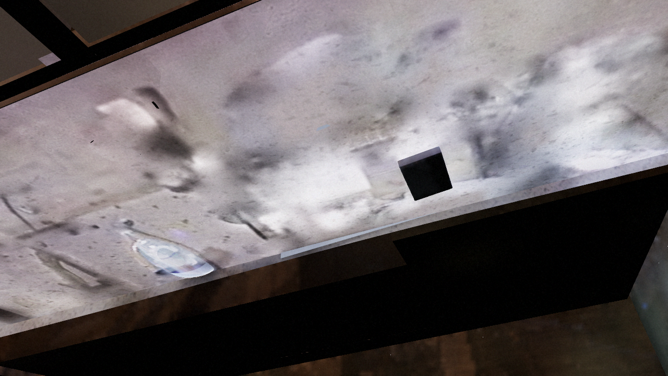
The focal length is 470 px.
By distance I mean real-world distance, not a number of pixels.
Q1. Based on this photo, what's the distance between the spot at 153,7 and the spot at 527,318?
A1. The distance separating the spot at 153,7 and the spot at 527,318 is roughly 1532 millimetres.

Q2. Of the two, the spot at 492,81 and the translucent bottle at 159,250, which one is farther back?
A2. Of the two, the spot at 492,81 and the translucent bottle at 159,250, the farther is the translucent bottle at 159,250.

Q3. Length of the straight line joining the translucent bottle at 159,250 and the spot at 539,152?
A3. From the translucent bottle at 159,250 to the spot at 539,152 it is 762 millimetres.

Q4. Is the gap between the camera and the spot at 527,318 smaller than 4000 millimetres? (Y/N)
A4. Y

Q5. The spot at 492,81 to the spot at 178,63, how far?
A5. The spot at 178,63 lies at a distance from the spot at 492,81 of about 428 millimetres.

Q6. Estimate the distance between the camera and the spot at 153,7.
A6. From the viewpoint of this photo, the spot at 153,7 is 536 millimetres away.

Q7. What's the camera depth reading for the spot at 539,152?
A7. The distance from the camera to the spot at 539,152 is 828 millimetres.

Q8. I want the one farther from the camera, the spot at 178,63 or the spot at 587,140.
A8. Of the spot at 178,63 and the spot at 587,140, the camera is farther from the spot at 587,140.

